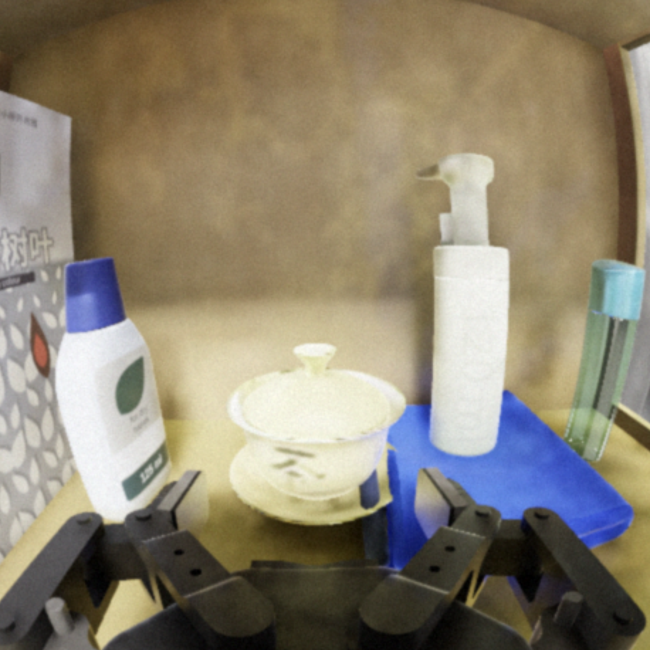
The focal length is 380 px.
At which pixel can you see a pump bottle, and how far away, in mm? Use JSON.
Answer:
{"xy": [473, 395], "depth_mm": 204}

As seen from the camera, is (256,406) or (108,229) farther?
(108,229)

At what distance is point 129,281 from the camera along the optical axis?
261mm

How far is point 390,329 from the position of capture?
278 mm

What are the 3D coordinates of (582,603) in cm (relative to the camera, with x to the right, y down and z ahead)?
(5.7, 5.6, 5.1)

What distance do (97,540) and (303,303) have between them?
0.695 ft

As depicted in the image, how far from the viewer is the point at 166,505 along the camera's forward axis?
101mm

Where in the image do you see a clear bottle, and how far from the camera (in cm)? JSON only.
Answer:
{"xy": [606, 383], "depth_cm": 19.7}

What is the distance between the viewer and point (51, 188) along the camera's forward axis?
0.189m

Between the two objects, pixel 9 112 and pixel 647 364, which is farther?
pixel 647 364

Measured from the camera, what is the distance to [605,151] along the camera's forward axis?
0.249 meters

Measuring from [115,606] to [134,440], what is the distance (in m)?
0.086

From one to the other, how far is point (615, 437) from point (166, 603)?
33.3 centimetres

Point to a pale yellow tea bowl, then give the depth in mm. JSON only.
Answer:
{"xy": [287, 471], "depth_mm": 157}

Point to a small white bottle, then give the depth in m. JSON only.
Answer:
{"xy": [112, 471], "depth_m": 0.156}

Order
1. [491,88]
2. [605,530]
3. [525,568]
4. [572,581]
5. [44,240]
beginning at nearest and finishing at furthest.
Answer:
[572,581] < [525,568] < [605,530] < [44,240] < [491,88]

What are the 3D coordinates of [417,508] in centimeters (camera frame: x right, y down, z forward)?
(3.8, 7.2, 13.5)

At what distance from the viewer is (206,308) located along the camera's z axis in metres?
0.269

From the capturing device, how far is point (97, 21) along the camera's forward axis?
0.683 ft

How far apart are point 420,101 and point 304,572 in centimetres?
29.0

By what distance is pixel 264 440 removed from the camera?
0.155m
